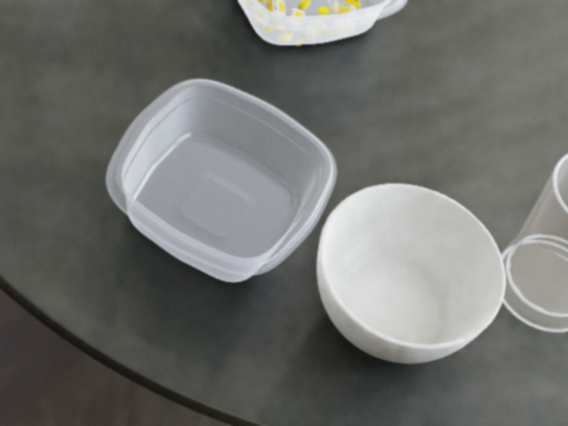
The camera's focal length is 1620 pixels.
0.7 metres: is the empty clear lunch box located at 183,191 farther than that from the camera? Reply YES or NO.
YES.
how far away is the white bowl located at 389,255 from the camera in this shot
1.42 metres.
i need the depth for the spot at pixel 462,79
1.57 metres.
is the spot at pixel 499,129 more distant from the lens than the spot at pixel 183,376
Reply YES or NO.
YES.
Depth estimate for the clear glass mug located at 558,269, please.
1.36 metres.
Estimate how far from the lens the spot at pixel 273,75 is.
1.53 metres.
